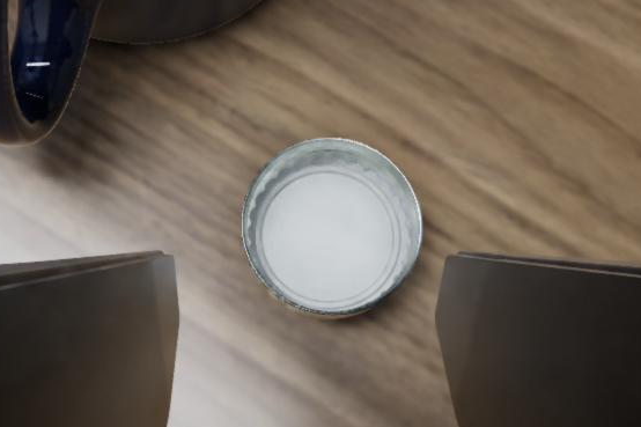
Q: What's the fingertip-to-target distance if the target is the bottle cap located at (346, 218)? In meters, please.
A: Roughly 0.084 m.
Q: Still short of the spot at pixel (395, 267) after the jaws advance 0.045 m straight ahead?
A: yes
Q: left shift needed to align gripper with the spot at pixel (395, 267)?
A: no
